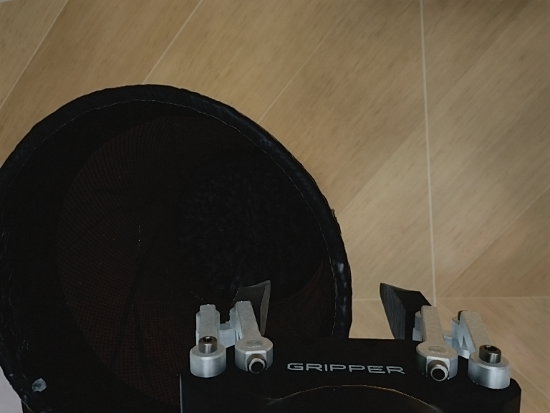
How far left or right should I steer the arm to line up with the spot at x=542, y=159?
[A] 23.5 centimetres left [B] 23.5 centimetres right
=> B
In the gripper's own coordinates, how far up or down is the spot at x=382, y=202 from its approach axis?
=> 1.9 centimetres up
Relative to my fingertips, how far to the side is the spot at x=351, y=234?
[A] 4.4 centimetres right [B] 4.4 centimetres left
=> A
I need to line up with the spot at x=382, y=202. How far sideways?
[A] 7.6 centimetres right [B] 7.6 centimetres left
=> A
Tell me the along-axis distance from the gripper's tips to the spot at x=542, y=159.
[A] 33.9 centimetres [B] 22.4 centimetres [C] 51.3 centimetres [D] 14.8 centimetres
=> B
How far must the end effector move forward until its tips are level with the spot at x=382, y=202?
[A] 42.2 centimetres [B] 14.0 centimetres [C] 73.3 centimetres [D] 24.3 centimetres
=> D
For the gripper to line up with the spot at x=542, y=159, what vertical move in the gripper's own frame is needed?
[A] 6.8 centimetres down [B] 6.8 centimetres up
=> B
Looking down the gripper's axis, how far ahead of the tips is the spot at x=351, y=234?
[A] 4.5 centimetres [B] 14.0 centimetres [C] 8.0 centimetres [D] 24.7 centimetres
=> D
